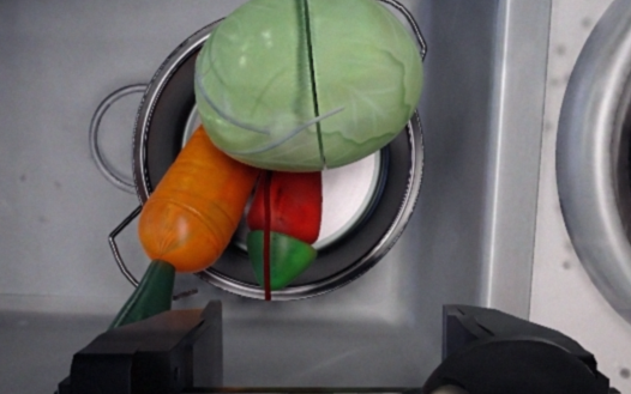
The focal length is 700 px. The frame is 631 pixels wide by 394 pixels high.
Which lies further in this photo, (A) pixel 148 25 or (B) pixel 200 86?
(A) pixel 148 25

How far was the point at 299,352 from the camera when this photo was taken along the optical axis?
257 mm

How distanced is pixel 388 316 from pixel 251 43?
0.131 meters

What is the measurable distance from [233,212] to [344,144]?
0.046 meters

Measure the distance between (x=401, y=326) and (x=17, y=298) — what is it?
0.153 metres

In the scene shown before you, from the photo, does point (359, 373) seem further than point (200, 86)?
Yes

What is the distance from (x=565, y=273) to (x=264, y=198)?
0.099m

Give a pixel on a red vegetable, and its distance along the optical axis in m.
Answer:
[292,201], 0.239 m

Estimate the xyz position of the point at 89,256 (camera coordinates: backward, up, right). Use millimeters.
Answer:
(-280, -24, -90)

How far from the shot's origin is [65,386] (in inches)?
4.74

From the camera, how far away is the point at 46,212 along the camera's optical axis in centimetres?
27.9

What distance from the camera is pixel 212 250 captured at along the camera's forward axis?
22.5 centimetres

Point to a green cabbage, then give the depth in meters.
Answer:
(311,59), 0.214 meters

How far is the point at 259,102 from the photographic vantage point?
0.202m

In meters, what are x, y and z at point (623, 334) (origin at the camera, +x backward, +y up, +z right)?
(-0.217, -0.043, 0.096)

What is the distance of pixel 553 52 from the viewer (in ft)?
0.692

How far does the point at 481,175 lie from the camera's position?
216mm

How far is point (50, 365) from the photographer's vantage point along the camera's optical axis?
0.241m

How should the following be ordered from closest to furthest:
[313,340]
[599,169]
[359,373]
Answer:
1. [599,169]
2. [359,373]
3. [313,340]
